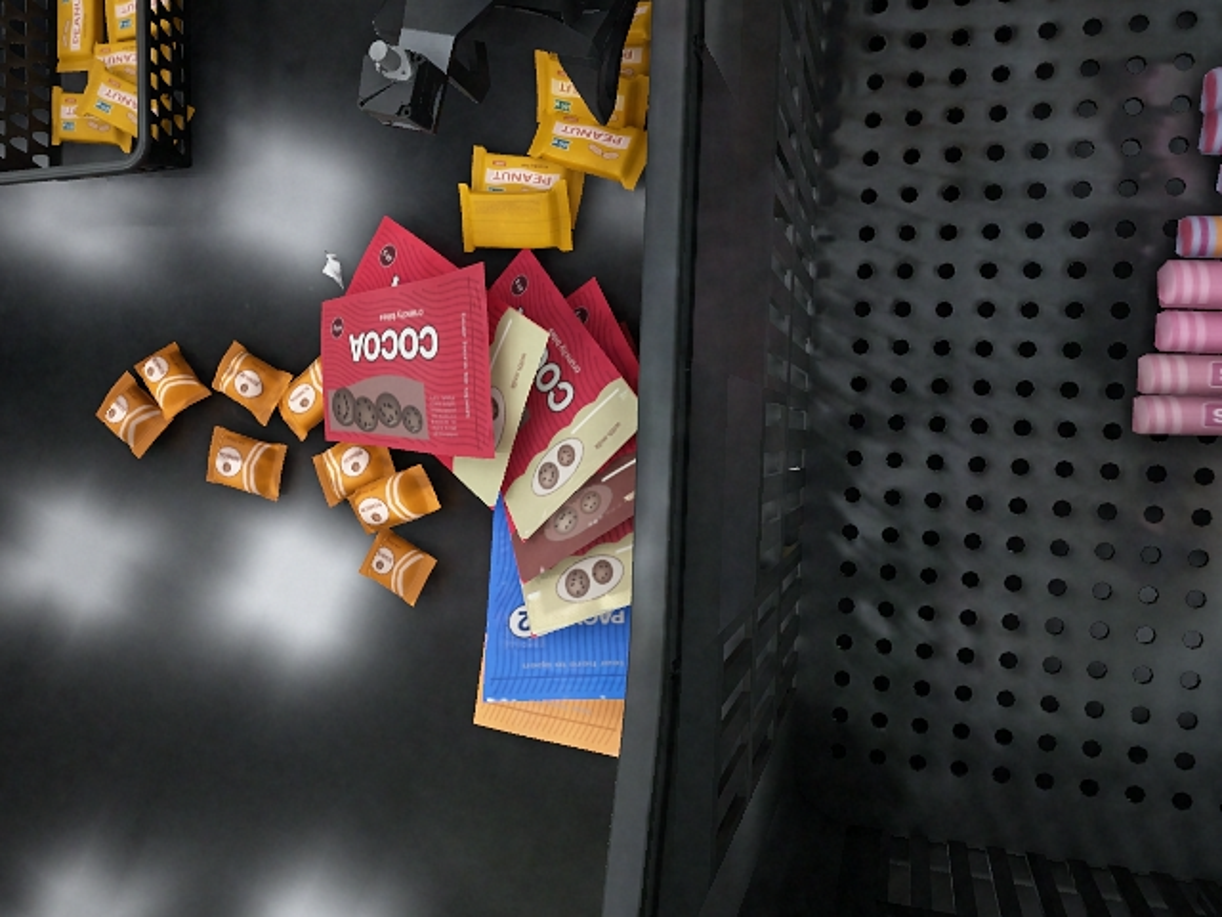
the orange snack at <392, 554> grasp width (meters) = 0.031
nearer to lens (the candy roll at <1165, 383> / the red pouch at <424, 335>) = candy roll
